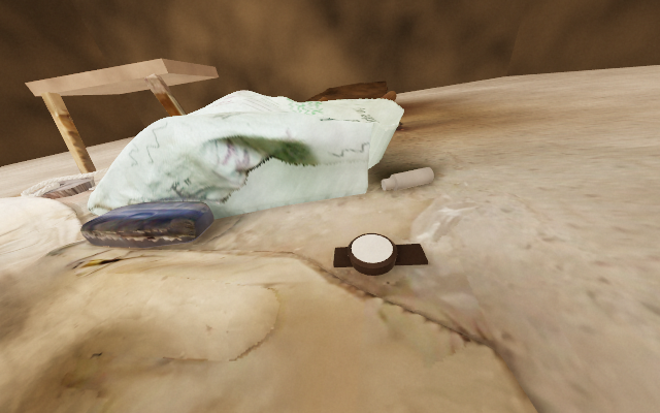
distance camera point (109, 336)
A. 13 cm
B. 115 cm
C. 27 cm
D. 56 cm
A. 13 cm
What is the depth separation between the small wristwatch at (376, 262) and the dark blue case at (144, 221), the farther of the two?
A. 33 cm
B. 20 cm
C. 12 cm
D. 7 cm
D. 7 cm
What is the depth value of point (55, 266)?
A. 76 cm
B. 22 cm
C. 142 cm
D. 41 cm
B. 22 cm
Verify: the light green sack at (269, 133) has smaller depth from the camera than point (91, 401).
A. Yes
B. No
B. No
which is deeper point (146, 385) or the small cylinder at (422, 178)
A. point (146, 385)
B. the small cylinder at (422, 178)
B. the small cylinder at (422, 178)
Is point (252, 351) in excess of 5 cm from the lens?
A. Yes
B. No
A. Yes
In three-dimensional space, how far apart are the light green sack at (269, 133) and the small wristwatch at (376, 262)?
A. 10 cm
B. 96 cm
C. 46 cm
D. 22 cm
D. 22 cm
